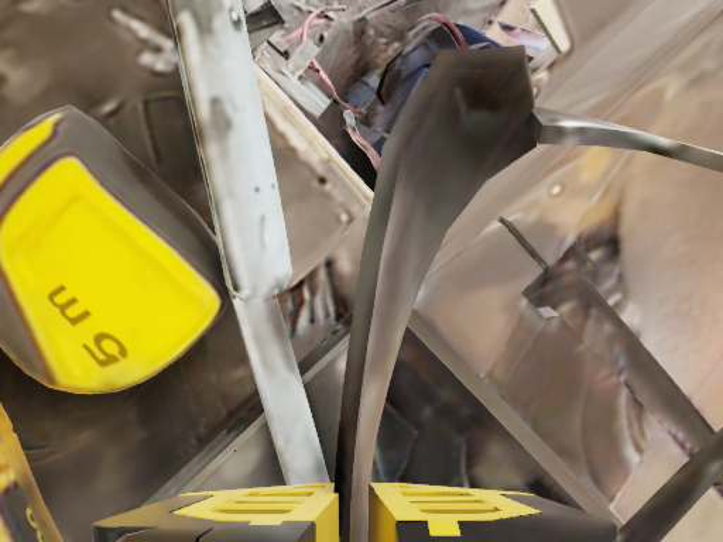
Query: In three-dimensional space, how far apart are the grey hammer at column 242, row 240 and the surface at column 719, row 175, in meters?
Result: About 0.148 m.
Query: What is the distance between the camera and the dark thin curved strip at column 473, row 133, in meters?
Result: About 0.123 m.
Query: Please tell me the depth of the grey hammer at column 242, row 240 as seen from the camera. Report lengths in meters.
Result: About 0.231 m.
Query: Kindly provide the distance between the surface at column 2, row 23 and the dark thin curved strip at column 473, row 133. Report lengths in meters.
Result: About 0.197 m.
